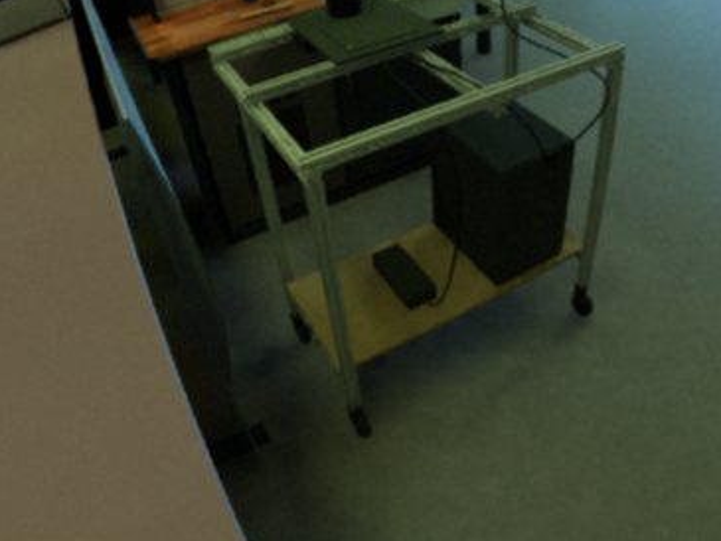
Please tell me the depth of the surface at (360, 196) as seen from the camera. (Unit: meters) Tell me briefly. Somewhere near 1.64 metres.
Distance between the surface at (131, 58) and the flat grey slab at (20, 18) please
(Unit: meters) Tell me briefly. 1.66 metres
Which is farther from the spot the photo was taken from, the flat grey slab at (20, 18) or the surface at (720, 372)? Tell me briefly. The surface at (720, 372) is farther.
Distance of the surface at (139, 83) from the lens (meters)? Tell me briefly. The camera is 2.29 metres from the surface at (139, 83).
